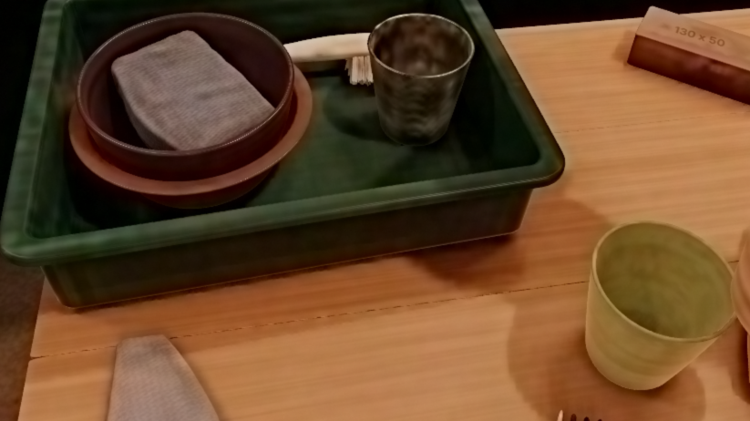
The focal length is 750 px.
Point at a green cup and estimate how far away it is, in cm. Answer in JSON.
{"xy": [685, 302], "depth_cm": 45.4}
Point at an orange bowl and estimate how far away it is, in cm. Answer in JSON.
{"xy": [303, 108], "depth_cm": 52.6}
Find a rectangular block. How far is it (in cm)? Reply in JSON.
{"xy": [681, 45], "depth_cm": 65.2}
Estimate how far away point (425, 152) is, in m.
0.580
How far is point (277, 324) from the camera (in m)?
0.466
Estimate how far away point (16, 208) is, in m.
0.424
